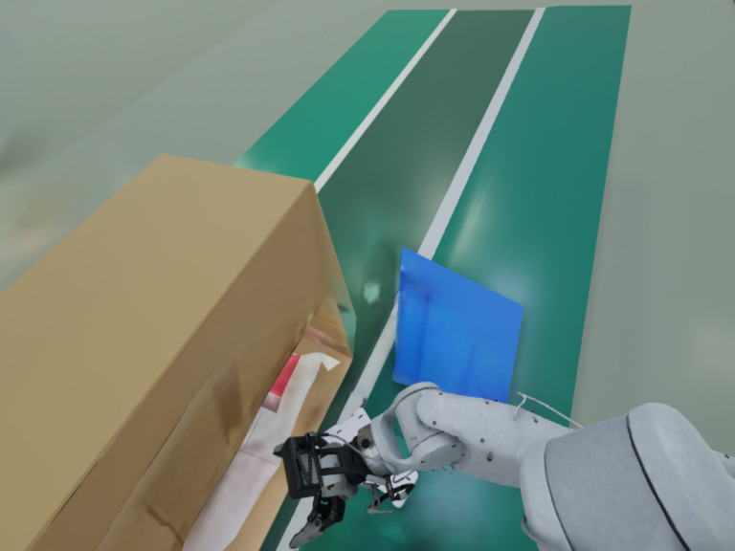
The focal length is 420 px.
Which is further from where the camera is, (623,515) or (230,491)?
(230,491)

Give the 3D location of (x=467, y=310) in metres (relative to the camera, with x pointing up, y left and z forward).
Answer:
(-0.083, -0.238, 1.012)

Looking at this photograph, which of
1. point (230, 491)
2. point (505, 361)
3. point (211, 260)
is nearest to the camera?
point (211, 260)

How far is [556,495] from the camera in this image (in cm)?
29.5

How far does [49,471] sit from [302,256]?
0.39 m

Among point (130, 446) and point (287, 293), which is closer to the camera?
point (130, 446)

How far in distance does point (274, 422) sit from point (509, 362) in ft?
1.65

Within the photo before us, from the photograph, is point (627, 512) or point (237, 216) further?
point (237, 216)

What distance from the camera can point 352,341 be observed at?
0.91 metres

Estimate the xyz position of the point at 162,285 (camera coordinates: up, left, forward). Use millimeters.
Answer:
(-12, 249, 516)

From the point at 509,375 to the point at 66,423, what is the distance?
30.02 inches

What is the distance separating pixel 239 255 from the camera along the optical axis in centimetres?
51.6

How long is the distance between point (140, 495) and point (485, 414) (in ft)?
1.38

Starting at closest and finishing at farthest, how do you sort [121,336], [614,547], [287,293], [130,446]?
[614,547] < [130,446] < [121,336] < [287,293]

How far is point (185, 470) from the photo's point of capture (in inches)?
21.74

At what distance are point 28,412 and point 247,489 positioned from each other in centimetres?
45.9

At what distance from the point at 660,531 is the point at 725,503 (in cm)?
4.0

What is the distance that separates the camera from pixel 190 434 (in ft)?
1.81

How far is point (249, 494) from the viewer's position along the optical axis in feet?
2.58

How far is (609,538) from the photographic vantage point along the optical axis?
10.51 inches

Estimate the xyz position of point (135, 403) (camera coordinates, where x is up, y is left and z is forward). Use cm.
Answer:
(-12.0, 21.8, 39.9)

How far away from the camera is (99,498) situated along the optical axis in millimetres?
390

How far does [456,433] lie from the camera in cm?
53.3
